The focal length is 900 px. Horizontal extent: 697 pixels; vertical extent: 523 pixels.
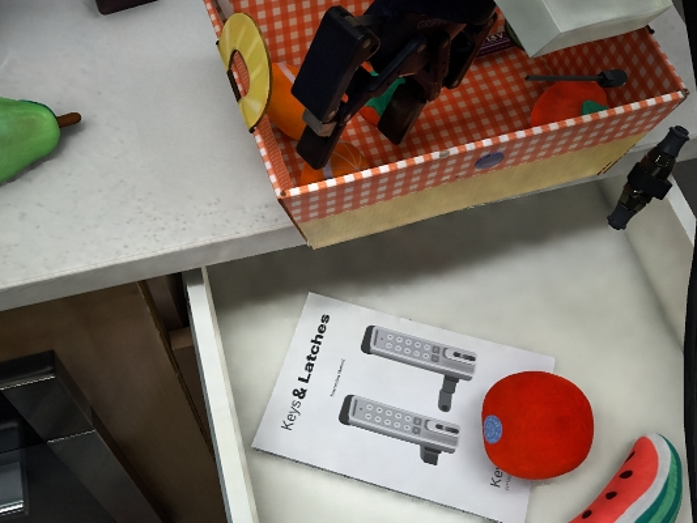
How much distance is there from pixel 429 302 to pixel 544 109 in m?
0.217

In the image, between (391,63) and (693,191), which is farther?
(693,191)

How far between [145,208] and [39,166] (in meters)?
0.087

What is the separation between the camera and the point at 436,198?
582mm

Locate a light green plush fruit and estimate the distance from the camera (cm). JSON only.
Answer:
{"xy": [26, 131], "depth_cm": 61.5}

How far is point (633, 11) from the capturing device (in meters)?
0.461

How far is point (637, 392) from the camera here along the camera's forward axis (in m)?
0.723

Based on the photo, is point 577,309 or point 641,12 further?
point 577,309

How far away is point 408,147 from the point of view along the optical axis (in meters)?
0.637

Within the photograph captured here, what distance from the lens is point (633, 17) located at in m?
0.464

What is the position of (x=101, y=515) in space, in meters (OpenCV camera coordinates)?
(-0.279, 0.287, 1.016)

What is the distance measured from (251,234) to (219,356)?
9.3 centimetres

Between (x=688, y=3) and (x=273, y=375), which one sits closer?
(x=688, y=3)

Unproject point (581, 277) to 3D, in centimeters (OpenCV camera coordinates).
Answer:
(20.1, 1.4, 77.6)

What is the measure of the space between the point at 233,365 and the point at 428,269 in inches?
7.34

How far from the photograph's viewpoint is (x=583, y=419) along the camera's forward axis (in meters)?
0.637

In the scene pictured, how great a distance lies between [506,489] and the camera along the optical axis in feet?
2.227

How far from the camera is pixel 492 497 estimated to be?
67.4 cm
